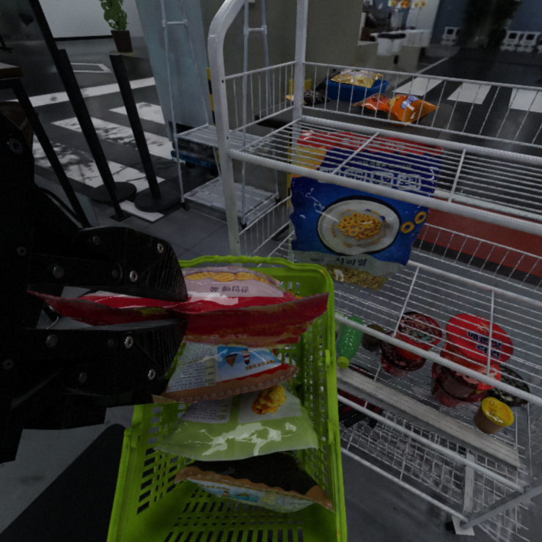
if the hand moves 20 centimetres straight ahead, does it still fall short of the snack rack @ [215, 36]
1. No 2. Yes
1
